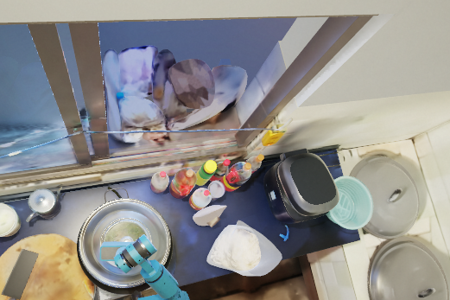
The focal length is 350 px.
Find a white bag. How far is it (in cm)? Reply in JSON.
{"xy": [224, 250], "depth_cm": 157.5}
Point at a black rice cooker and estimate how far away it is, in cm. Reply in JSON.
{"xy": [295, 173], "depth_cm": 159.1}
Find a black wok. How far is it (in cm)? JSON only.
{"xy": [137, 294], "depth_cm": 131.3}
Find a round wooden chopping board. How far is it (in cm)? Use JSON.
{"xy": [69, 291], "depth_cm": 140.9}
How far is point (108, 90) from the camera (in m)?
1.43
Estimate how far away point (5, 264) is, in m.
1.37
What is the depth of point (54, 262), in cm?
141.6
